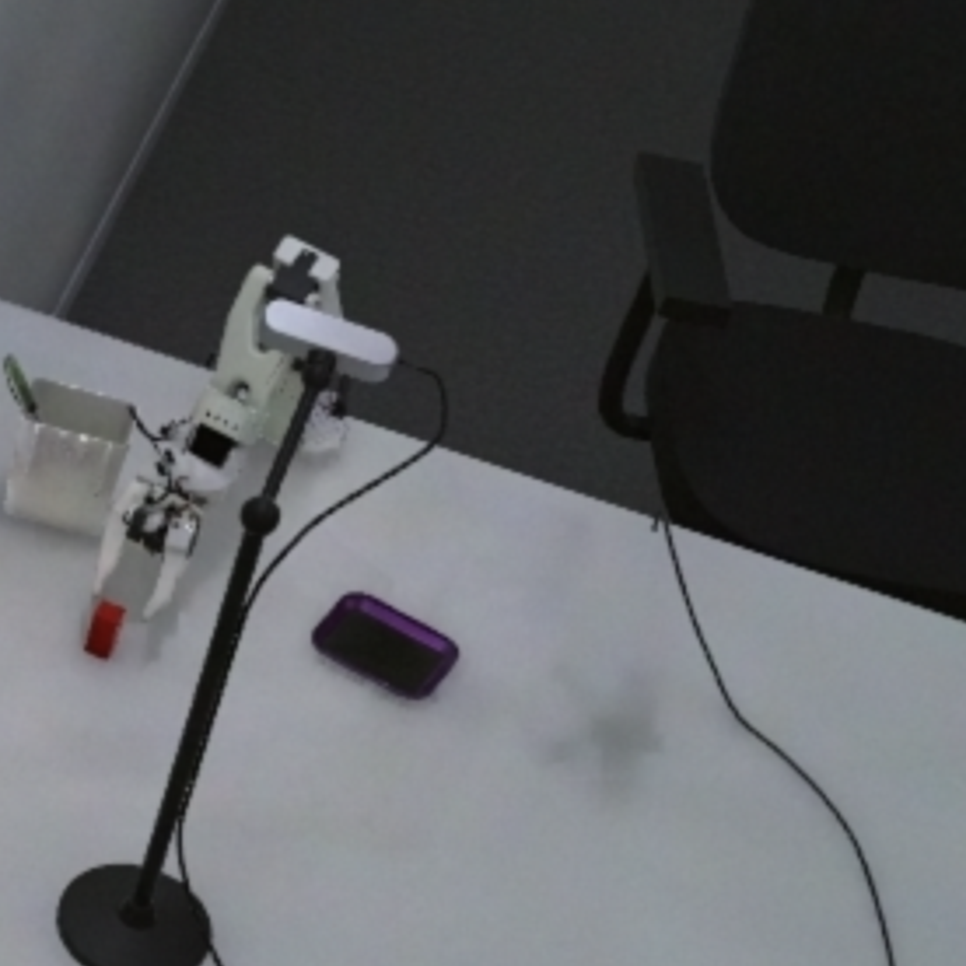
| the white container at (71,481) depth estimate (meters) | 2.5 |
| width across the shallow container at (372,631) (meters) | 0.1 |
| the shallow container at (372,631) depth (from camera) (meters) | 2.5 |
